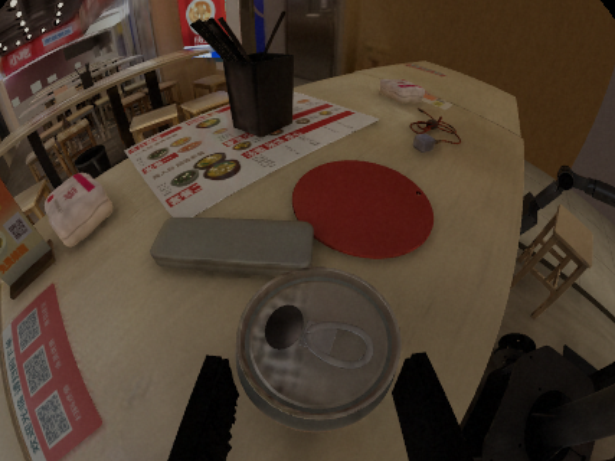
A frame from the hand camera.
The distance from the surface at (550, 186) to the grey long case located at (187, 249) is 32 inches.
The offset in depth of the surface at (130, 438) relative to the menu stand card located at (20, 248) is -3 inches.
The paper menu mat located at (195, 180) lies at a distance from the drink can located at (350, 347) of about 13 inches.
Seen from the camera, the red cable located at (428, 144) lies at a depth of 16 inches.
